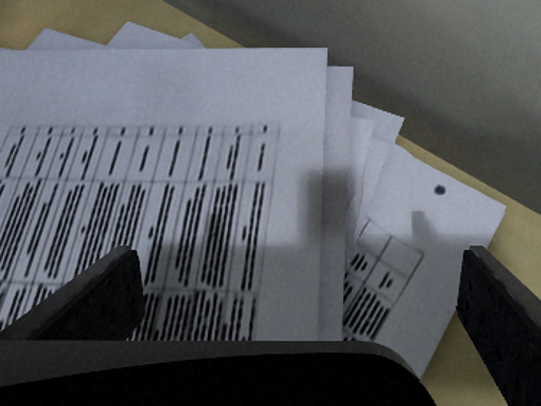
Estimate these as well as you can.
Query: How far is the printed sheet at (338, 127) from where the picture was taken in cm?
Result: Roughly 21.2 cm
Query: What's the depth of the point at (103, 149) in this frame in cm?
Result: Roughly 23.1 cm
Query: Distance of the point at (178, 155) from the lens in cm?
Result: Roughly 22.0 cm
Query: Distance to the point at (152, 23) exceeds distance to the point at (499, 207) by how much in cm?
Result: Roughly 10.0 cm
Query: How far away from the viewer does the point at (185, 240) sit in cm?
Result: Roughly 20.1 cm
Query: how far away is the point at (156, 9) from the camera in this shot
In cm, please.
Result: Roughly 29.8 cm
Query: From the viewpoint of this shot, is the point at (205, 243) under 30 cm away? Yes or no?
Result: Yes
